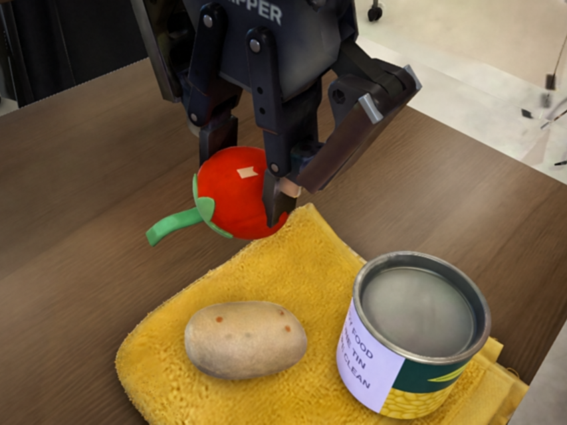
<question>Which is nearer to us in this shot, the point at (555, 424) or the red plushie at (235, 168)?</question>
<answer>The red plushie at (235, 168), it seems.</answer>
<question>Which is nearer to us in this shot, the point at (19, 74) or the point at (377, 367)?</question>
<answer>The point at (377, 367), it seems.</answer>
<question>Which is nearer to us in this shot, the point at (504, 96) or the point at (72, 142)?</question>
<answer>The point at (72, 142), it seems.</answer>
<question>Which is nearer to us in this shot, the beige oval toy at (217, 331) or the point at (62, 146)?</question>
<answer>The beige oval toy at (217, 331), it seems.</answer>
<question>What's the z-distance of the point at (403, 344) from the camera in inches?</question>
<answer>Around 9.4 inches.</answer>
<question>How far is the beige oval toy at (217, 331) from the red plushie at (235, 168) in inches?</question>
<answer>Approximately 3.1 inches.</answer>
